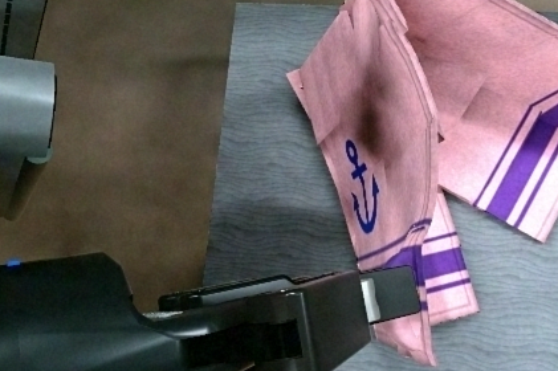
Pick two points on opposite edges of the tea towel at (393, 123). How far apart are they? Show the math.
Actual span ≈ 25.0 cm
Opposite edges: (306, 60), (547, 235)
Apparent span = √((547 - 306)² + (235 - 60)²) = 298 px
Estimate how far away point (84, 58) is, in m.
0.638
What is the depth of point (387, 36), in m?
0.313
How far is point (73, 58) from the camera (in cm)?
64.1
